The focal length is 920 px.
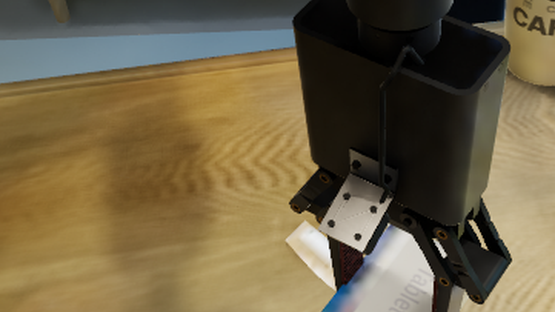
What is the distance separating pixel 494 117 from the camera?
1.391 feet

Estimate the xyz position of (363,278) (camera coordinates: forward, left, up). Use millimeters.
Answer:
(583, -55, -79)

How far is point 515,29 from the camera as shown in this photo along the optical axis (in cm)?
84.9

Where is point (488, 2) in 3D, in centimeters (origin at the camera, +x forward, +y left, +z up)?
(116.4, -26.9, 19.6)

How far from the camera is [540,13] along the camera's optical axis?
81.3 centimetres

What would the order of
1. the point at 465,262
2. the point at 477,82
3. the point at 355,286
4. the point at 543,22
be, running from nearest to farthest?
the point at 477,82 → the point at 465,262 → the point at 355,286 → the point at 543,22

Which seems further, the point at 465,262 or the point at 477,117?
the point at 465,262

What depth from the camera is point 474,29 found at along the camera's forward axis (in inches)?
16.25

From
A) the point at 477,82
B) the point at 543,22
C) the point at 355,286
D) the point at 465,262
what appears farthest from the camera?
the point at 543,22

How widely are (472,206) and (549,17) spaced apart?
1.342ft

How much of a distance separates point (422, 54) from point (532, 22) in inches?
18.11

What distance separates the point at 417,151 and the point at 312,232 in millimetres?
362

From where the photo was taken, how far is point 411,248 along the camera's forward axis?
1.956 ft

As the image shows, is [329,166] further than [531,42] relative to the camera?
No

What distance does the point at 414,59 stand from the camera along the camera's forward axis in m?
0.398

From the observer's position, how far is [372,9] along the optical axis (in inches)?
15.02

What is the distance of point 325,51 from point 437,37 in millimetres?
52

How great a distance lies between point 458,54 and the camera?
0.402 metres

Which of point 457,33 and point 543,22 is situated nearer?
point 457,33

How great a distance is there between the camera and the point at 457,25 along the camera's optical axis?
41.6 centimetres

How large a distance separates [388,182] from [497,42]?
0.289ft

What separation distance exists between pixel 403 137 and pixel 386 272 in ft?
0.587

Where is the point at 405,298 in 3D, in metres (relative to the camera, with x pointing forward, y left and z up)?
(0.571, -0.080, -0.090)
